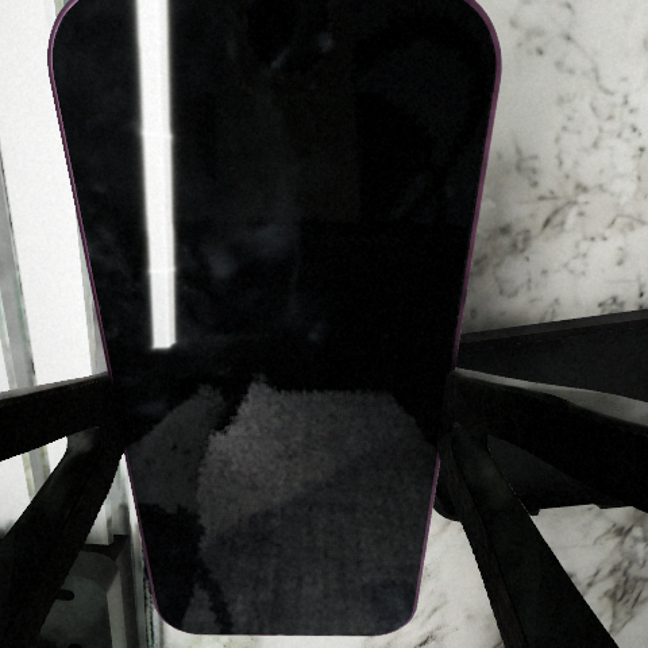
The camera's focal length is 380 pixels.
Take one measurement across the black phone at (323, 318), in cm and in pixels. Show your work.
Actual span ≈ 7.0 cm
Edges: (97, 318), (463, 318)
Span in the image = 463 − 97 = 366 px
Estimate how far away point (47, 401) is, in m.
0.06
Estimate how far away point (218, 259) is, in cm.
6.8
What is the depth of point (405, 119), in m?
0.06
